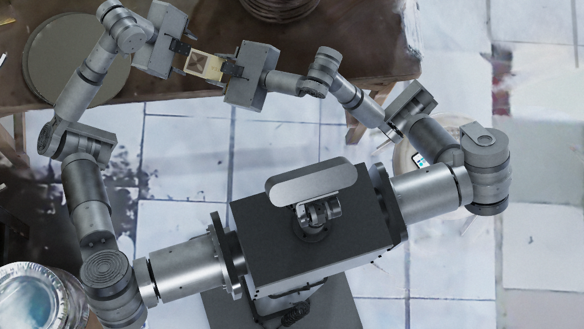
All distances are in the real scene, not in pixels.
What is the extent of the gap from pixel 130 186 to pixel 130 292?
51.98 inches

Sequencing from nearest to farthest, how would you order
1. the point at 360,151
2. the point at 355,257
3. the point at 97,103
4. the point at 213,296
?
the point at 355,257 < the point at 97,103 < the point at 213,296 < the point at 360,151

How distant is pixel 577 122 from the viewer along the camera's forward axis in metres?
2.993

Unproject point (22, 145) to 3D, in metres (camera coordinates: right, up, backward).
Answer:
(-0.849, 0.058, -2.574)

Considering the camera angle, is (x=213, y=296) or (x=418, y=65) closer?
(x=418, y=65)

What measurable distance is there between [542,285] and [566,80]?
0.768 m

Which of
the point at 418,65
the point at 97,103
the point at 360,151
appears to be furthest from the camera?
the point at 360,151

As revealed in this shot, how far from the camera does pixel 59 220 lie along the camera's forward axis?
2.768m

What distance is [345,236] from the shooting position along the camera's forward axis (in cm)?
152.7

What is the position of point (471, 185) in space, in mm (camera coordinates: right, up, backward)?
(356, -41, -1623)

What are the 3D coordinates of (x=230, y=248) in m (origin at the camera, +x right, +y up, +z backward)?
(-0.118, -0.159, -1.560)

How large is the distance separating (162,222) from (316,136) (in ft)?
2.029

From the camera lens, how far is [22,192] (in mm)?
2781

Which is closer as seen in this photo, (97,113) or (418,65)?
(418,65)

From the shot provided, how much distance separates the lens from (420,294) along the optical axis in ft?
9.180

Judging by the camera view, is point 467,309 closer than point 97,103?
No

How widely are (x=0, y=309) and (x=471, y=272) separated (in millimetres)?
1575

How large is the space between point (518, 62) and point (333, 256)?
5.857ft

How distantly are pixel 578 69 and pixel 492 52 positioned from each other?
329mm

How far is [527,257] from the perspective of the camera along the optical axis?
2.857m

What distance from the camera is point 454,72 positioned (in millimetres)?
3004

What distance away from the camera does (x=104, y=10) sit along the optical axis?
5.237ft

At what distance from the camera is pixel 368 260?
66.20 inches
